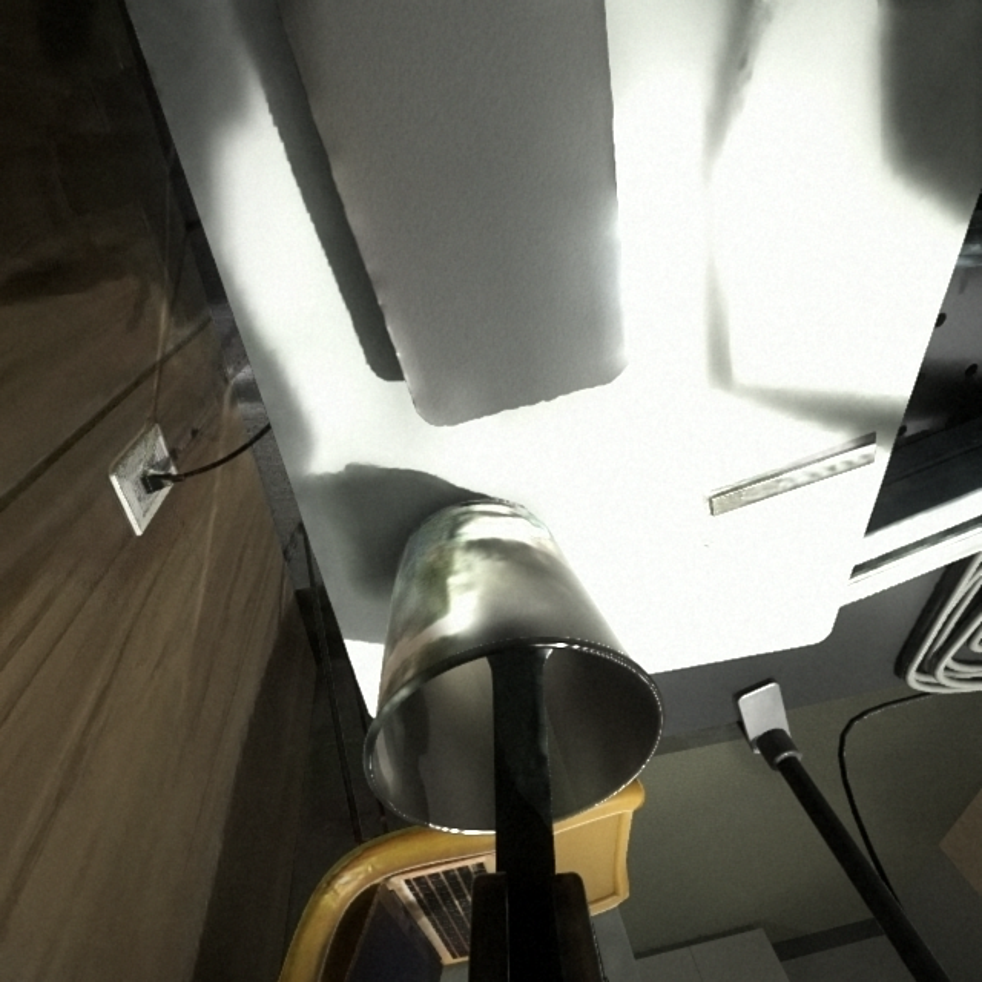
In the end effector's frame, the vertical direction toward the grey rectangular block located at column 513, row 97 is up.
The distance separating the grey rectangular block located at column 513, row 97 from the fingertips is 6.2 inches.
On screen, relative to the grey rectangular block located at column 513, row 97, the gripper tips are lower.
